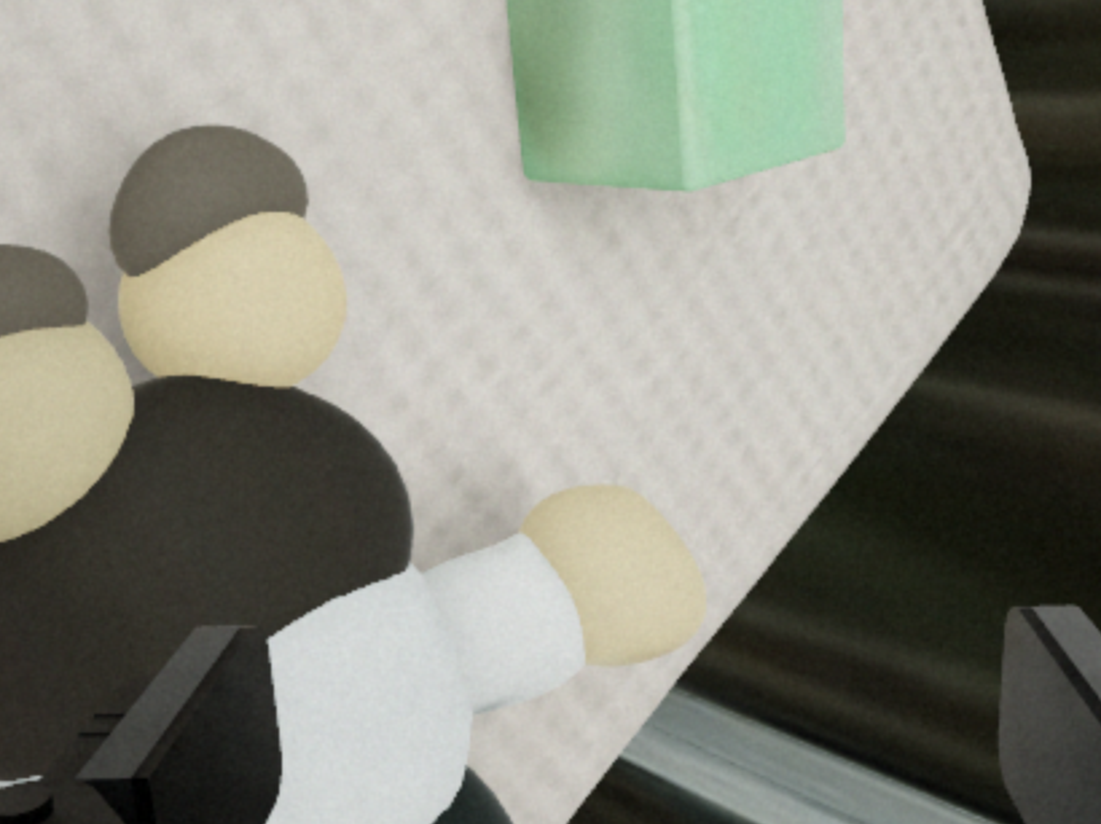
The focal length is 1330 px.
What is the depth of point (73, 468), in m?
0.196
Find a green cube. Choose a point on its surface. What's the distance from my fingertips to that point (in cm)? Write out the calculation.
Where the fingertips would meet: at (635, 673), depth: about 15.7 cm
Green cube: at (672, 92), depth: about 26.4 cm
Ahead = object depth - fingertip depth = 26.4 - 15.7 = 10.7 cm
Right of the fingertips: about 0.9 cm
Down from the fingertips: about -10.2 cm
Total distance = sqrt(ahead^2 + right^2 + down^2) = sqrt(10.7^2 + 0.9^2 + (-10.2)^2) = 14.8 cm
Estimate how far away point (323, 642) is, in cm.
21.9
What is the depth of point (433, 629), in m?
0.241
